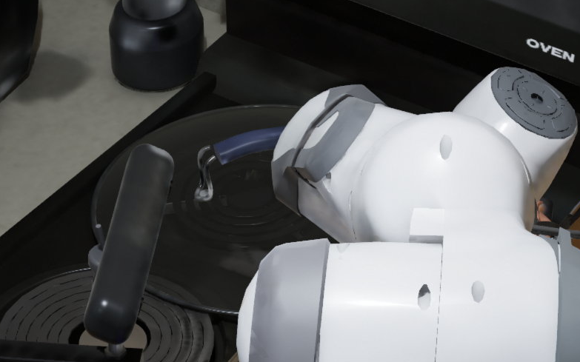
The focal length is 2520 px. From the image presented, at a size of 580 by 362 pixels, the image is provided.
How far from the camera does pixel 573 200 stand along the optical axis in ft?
7.563

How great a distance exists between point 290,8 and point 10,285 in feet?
1.340

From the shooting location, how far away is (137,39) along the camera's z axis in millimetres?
2520

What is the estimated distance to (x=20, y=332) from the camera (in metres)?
2.192

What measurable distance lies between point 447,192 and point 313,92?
104.8 cm

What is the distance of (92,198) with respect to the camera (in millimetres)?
2327

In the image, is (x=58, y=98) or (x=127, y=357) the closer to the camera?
(x=127, y=357)

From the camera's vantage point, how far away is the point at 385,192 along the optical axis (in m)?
1.410

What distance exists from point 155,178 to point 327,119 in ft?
0.394

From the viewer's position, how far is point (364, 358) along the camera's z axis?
1330mm

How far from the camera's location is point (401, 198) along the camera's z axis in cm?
140.5

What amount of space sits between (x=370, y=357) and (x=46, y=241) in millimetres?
1016

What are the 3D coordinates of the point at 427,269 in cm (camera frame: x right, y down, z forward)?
(7.3, 4.7, 134.5)

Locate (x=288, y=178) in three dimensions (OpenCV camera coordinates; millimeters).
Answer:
(-1, -2, 1733)

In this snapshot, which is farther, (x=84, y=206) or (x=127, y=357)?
(x=84, y=206)

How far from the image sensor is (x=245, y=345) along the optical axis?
135.8 centimetres

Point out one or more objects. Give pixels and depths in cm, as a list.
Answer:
- blender (158, 49): 252.2 cm

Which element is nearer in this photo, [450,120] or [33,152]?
[450,120]
